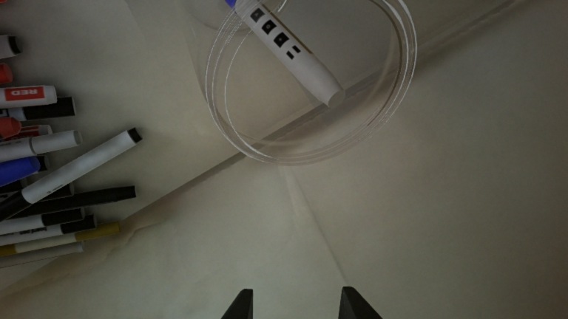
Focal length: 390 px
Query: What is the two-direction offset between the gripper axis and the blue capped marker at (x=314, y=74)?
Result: Right by 1.3 cm, up by 3.6 cm.
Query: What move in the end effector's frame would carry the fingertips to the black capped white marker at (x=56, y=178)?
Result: Left by 20.0 cm, down by 6.9 cm, forward by 21.5 cm.
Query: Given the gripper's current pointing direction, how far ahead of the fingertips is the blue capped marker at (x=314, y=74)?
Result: Approx. 13.9 cm.
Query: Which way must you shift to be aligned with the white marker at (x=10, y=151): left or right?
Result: Left.
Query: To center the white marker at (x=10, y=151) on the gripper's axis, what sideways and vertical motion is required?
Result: Left by 21.5 cm, down by 3.4 cm.
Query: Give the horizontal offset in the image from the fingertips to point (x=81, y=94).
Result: Left by 16.9 cm.
